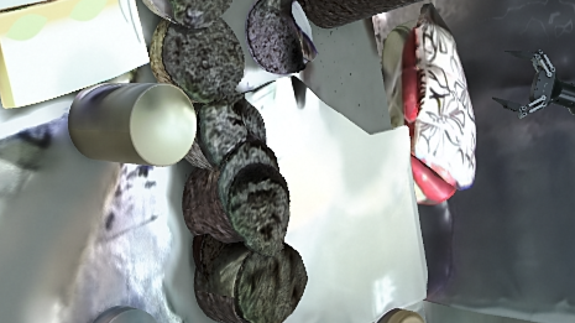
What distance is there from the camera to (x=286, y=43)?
2297 mm

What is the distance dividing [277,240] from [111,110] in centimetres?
53.2

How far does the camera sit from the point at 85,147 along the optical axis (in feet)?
6.304

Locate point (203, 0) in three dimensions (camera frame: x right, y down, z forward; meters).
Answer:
(-0.176, -0.334, 2.070)

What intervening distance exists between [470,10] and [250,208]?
68.62 inches

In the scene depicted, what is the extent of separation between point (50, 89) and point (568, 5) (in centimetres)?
197.9

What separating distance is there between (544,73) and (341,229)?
62.7cm

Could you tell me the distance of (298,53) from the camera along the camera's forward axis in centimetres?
232.0

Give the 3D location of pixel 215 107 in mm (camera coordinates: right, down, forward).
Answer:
(-151, -115, 2088)

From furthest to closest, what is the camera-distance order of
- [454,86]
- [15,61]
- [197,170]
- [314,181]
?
[454,86], [314,181], [197,170], [15,61]

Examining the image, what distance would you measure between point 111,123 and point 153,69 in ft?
0.904

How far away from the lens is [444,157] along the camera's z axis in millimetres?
2945

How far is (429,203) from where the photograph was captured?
9.803 feet

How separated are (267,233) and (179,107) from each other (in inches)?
16.51

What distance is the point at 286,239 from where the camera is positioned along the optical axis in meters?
2.351

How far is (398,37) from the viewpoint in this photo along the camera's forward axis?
2855 millimetres

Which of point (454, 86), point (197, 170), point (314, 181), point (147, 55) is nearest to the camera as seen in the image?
point (147, 55)

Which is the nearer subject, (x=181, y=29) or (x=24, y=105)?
(x=24, y=105)

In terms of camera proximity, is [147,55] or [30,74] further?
[147,55]

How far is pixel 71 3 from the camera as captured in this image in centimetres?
187.7

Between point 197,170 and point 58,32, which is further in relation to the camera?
point 197,170

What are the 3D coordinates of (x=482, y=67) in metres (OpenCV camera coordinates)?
(0.669, -0.321, 3.521)

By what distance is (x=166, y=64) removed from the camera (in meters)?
2.017
